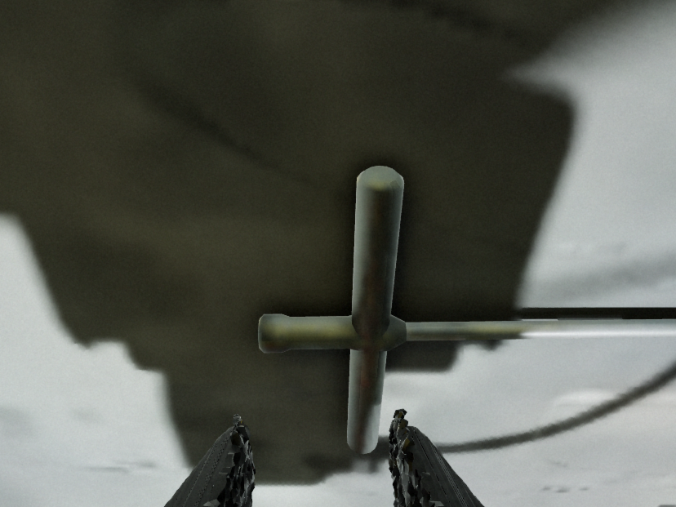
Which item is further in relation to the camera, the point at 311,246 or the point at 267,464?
the point at 267,464

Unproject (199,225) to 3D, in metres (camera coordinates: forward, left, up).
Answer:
(0.108, 0.028, 0.006)

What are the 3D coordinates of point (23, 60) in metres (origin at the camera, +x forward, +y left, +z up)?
(0.085, 0.052, 0.032)

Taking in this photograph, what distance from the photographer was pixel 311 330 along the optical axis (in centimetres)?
11.8

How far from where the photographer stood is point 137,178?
0.101m

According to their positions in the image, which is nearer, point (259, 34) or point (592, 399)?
point (259, 34)

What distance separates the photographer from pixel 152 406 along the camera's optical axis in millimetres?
149

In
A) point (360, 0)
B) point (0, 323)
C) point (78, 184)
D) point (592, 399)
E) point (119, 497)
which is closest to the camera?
point (360, 0)

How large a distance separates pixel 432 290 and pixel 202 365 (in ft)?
0.203

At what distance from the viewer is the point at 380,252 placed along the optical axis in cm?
10.1

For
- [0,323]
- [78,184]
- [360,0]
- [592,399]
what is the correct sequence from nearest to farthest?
[360,0] → [78,184] → [0,323] → [592,399]

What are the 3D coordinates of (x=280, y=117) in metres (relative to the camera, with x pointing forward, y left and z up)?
(0.093, 0.010, 0.024)

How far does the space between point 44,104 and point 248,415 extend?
0.098m

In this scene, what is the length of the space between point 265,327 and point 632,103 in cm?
8.3

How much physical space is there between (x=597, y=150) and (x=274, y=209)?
6.2cm

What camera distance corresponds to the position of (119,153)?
0.097m

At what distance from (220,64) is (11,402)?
4.65 inches

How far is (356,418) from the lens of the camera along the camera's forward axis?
13.8 centimetres

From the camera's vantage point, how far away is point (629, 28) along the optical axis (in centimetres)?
8.5

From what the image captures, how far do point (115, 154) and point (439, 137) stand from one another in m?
0.060

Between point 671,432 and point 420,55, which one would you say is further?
point 671,432

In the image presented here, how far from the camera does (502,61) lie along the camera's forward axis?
0.088 m

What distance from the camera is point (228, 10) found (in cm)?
8.1
